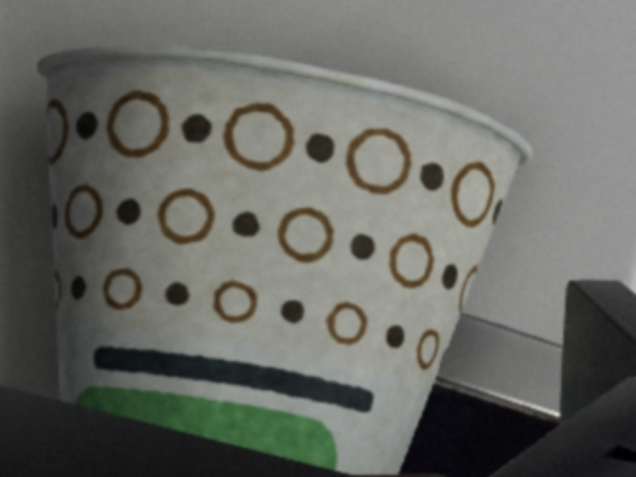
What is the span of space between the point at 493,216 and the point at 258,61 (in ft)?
0.22

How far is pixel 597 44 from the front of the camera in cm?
31.4

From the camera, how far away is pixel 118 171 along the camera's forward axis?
0.822ft

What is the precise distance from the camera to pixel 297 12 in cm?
30.6

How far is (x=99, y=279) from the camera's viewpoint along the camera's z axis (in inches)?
9.83

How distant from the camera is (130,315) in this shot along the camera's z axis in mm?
247

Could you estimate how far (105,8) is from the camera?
30.1 centimetres

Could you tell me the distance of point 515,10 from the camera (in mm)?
312

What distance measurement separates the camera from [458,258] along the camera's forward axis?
265mm

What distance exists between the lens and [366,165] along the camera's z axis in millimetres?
254

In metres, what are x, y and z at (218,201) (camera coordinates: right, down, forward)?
(-0.020, -0.008, 0.248)

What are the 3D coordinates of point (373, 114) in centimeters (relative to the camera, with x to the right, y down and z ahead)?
(1.2, -2.6, 25.5)

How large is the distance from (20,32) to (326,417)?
0.418 ft

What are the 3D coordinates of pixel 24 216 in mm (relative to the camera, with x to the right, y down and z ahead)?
(-73, -5, 296)
